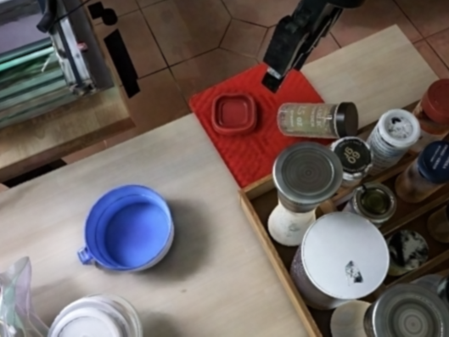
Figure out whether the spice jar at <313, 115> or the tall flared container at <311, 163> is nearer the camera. The tall flared container.
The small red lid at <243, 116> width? Roughly 66 mm.
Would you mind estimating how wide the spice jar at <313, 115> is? Roughly 45 mm.
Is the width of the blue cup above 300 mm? No.
